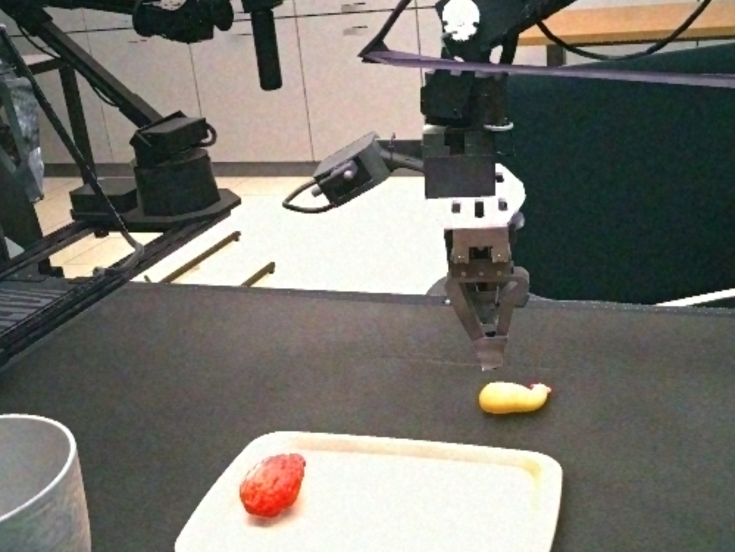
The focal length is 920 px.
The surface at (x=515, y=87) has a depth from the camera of 1.2 m.
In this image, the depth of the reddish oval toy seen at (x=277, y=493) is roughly 0.6 m.
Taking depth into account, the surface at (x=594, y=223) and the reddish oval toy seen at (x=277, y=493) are 0.8 m apart.
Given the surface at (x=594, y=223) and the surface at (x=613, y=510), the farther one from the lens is the surface at (x=594, y=223).
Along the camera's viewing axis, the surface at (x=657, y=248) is 1.3 m out.
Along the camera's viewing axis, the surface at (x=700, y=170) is 1.3 m out.
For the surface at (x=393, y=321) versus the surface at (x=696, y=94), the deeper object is the surface at (x=696, y=94).
